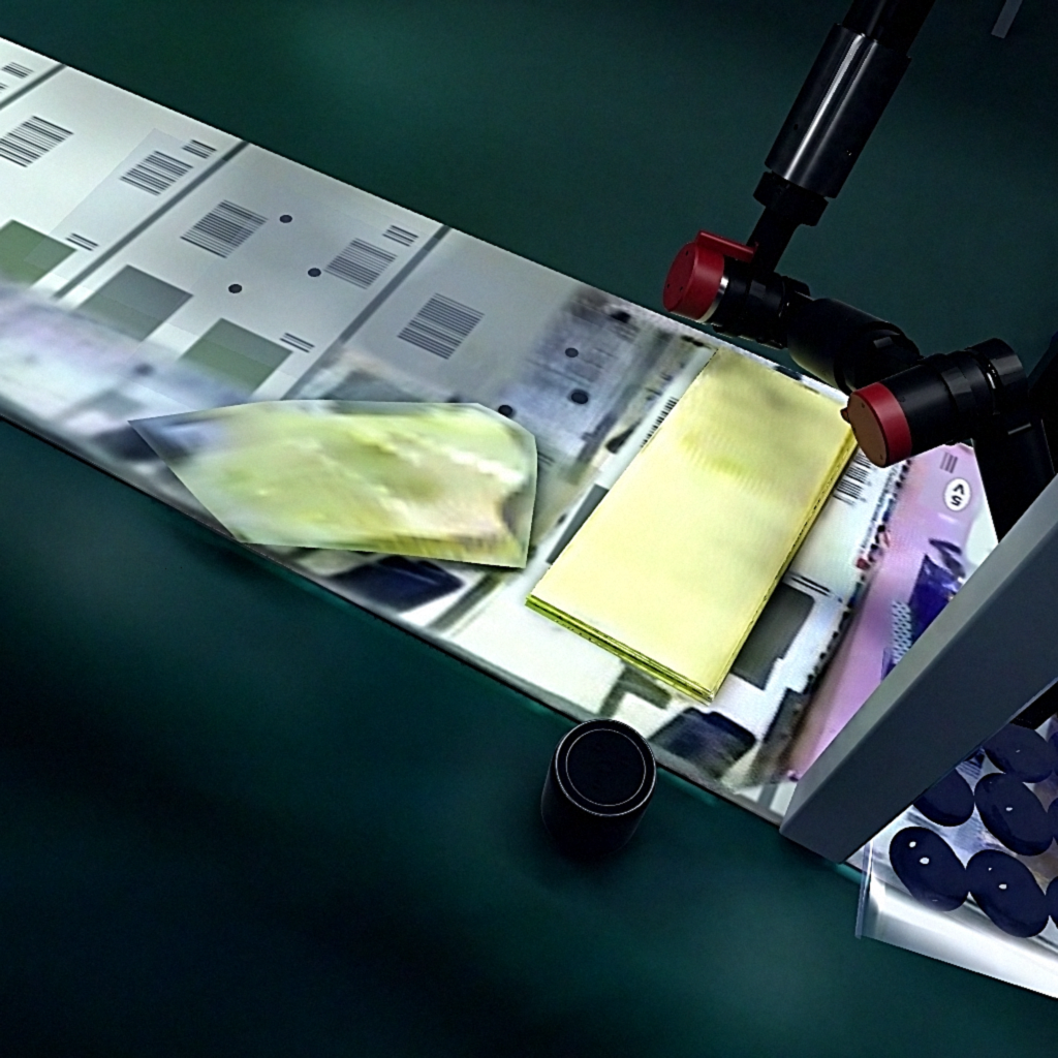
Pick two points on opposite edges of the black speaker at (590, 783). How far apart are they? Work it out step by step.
Real size: about 6.8 cm
Edges: (549, 763), (645, 811)
Apparent size = sqrt((645 - 549)^2 + (811 - 763)^2) = 107 px
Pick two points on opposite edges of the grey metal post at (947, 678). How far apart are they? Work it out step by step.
Real size: about 6.6 cm
Edges: (911, 647), (1005, 726)
Apparent size = sqrt((1005 - 911)^2 + (726 - 647)^2) = 123 px
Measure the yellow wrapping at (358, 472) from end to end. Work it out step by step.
Real size: about 30.9 cm
Edges: (157, 454), (536, 488)
Apparent size = sqrt((536 - 157)^2 + (488 - 454)^2) = 381 px
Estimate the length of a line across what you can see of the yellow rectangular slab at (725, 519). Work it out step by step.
Real size: about 15.3 cm
Edges: (629, 466), (788, 554)
Apparent size = sqrt((788 - 629)^2 + (554 - 466)^2) = 182 px
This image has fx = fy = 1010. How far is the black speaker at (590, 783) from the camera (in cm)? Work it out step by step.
Depth = focal length * real size / apparent size = 1010 * 6.8 / 107 = 64.2 cm
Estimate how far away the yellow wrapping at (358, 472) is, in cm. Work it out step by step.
Depth = focal length * real size / apparent size = 1010 * 30.9 / 381 = 81.9 cm
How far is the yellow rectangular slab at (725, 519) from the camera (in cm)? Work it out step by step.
Depth = focal length * real size / apparent size = 1010 * 15.3 / 182 = 84.9 cm
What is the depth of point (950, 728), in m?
0.519
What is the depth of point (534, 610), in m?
0.797
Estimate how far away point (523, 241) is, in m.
2.174
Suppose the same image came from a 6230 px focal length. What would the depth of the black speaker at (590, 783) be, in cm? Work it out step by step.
Depth = focal length * real size / apparent size = 6230 * 6.8 / 107 = 395.9 cm
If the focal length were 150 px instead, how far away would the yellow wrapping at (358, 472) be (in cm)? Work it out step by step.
Depth = focal length * real size / apparent size = 150 * 30.9 / 381 = 12.2 cm
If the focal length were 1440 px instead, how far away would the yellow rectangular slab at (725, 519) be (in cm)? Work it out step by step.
Depth = focal length * real size / apparent size = 1440 * 15.3 / 182 = 121.1 cm
